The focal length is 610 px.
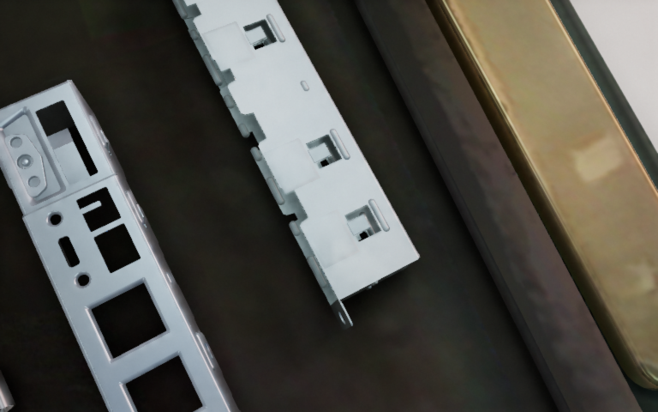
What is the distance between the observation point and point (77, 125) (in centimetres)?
16.6

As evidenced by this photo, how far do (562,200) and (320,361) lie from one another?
9.1 centimetres

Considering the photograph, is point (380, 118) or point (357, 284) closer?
point (357, 284)

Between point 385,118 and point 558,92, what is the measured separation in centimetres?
5.8

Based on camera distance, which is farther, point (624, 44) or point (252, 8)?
point (624, 44)

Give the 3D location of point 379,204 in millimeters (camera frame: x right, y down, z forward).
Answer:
(15, 0, 180)

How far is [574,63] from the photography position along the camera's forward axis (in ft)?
0.68

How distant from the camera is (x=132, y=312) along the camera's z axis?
0.18 meters

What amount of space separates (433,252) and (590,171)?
58 mm

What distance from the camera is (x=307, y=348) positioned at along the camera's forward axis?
0.597ft

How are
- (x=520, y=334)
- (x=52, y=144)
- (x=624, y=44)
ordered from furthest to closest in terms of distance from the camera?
(x=624, y=44) → (x=520, y=334) → (x=52, y=144)

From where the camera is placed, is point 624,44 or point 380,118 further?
point 624,44

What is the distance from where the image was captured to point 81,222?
15.7 centimetres

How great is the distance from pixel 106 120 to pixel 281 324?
0.09 metres

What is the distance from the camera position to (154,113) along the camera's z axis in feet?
0.65

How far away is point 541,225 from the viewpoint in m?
0.19

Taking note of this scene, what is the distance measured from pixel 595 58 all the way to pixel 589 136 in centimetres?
3.7

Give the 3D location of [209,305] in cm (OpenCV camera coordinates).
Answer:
(-3.6, 3.0, 18.3)

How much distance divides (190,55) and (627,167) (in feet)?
0.49

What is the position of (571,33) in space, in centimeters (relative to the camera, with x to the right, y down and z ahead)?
(8.8, -6.2, 22.0)

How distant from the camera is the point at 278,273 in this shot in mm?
187

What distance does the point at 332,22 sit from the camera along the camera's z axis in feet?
0.69

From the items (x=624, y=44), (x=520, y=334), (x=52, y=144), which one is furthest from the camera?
(x=624, y=44)
